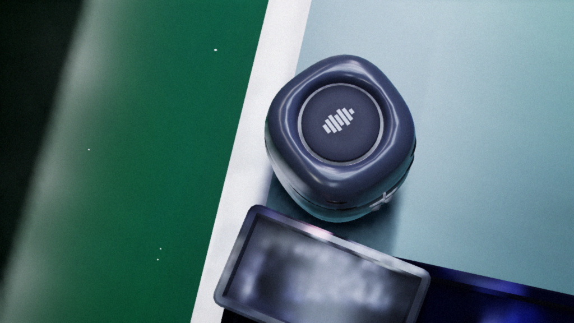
Input: Can you measure the spot at pixel 31,52 to the spot at pixel 125,66?
(1) 93 millimeters (2) 50 millimeters
Output: 1
Input: Measure how far the spot at pixel 50,245 and the speaker at pixel 339,121 are from each other.
(1) 666 millimeters (2) 304 millimeters (3) 139 millimeters (4) 1458 millimeters
Output: 2
Input: The spot at pixel 69,28 and the speaker at pixel 339,121: which is further from the camera?
(1) the spot at pixel 69,28 (2) the speaker at pixel 339,121
Output: 1
Input: How far does the spot at pixel 84,70 sit from the spot at pixel 313,20?
(1) 115 millimeters (2) 820 millimeters (3) 221 millimeters (4) 426 millimeters
Output: 3
Input: I need to know: is the spot at pixel 126,245 over 380 millimeters from the camera?
(1) No (2) Yes
Output: 2
